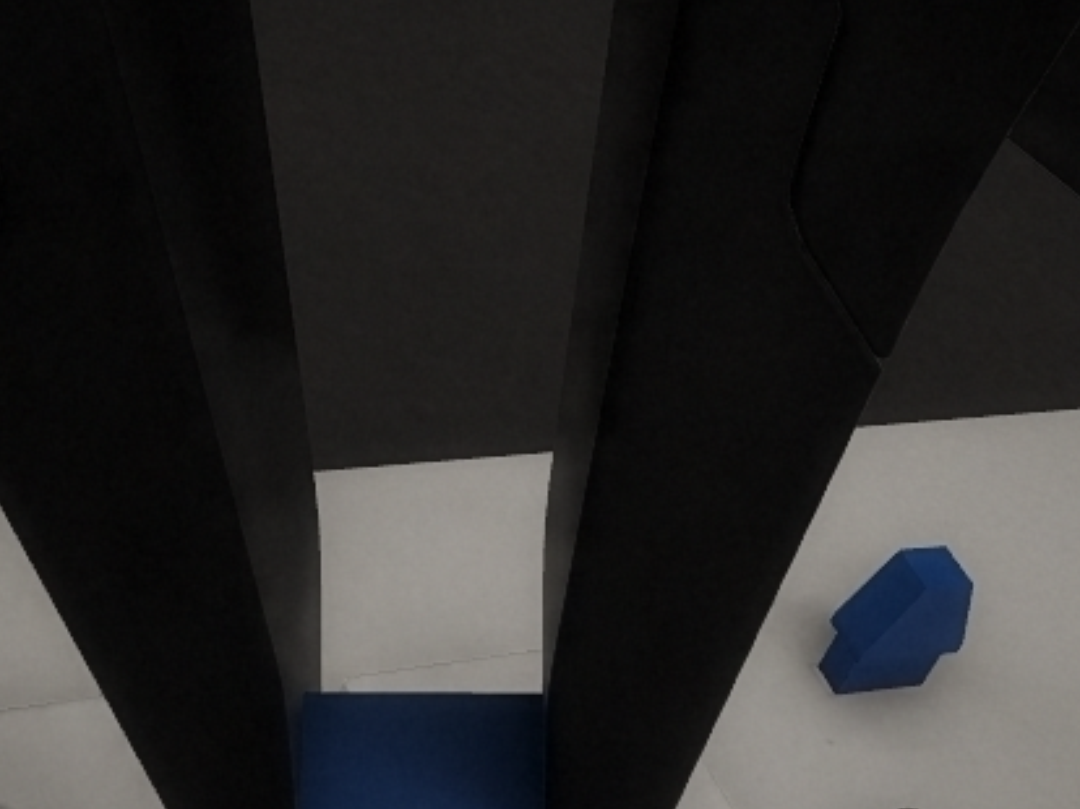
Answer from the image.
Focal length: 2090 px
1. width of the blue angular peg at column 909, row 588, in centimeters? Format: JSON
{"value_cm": 3.0}
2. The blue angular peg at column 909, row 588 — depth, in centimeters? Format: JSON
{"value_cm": 33.5}
